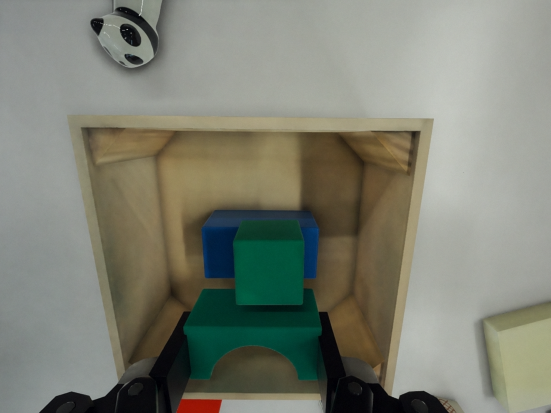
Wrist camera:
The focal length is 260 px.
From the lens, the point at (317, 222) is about 0.162m away.
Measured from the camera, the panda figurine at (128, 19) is 0.123m away.
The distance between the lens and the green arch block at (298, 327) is 0.111m.
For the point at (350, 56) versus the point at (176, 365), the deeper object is the point at (350, 56).
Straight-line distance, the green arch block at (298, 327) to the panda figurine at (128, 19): 0.163m.
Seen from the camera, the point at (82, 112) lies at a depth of 0.150m.
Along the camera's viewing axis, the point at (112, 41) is 0.122m out.
